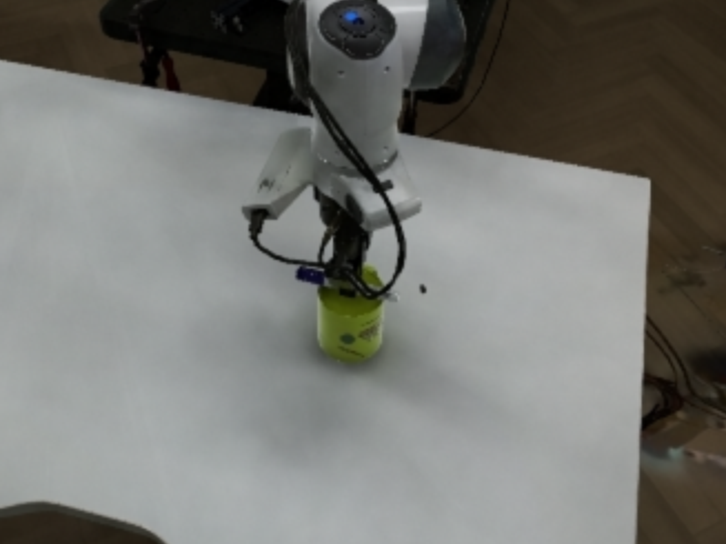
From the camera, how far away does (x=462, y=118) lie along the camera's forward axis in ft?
8.404

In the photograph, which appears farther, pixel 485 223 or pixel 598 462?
pixel 485 223

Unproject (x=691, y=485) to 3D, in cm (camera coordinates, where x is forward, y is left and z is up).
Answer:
(170.1, -72.9, -47.3)

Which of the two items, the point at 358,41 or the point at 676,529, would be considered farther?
the point at 676,529

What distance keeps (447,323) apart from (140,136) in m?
0.621

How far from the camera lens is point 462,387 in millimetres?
997

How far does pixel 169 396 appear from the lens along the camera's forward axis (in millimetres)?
973

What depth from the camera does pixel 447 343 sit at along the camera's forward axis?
3.429ft

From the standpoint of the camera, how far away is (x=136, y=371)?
3.271 ft

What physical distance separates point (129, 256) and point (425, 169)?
0.486 metres

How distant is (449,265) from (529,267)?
0.117m

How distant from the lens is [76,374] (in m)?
0.992

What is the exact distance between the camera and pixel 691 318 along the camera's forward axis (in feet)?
6.641

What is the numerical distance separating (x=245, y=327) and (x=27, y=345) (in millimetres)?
286

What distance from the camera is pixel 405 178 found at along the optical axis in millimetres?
789

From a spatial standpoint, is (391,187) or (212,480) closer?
(391,187)

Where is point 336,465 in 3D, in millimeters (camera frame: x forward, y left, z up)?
(915, 32, -231)
